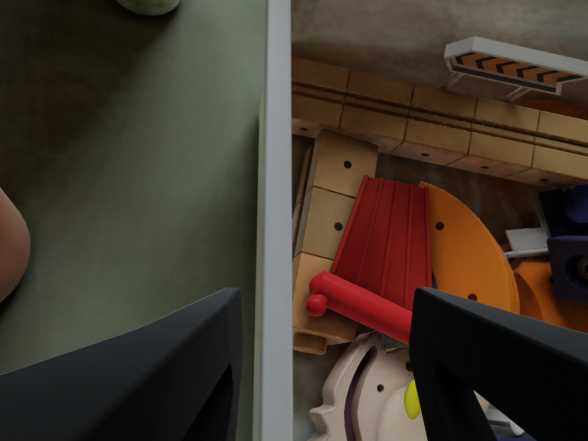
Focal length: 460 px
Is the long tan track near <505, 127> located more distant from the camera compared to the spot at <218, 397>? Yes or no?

Yes

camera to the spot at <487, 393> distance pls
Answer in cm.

About 5.4 centimeters

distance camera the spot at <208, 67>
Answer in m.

About 0.278 meters

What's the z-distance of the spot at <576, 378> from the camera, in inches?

About 1.5 inches

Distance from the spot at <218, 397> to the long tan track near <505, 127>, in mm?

About 232 millimeters

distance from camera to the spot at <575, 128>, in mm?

About 249 millimeters

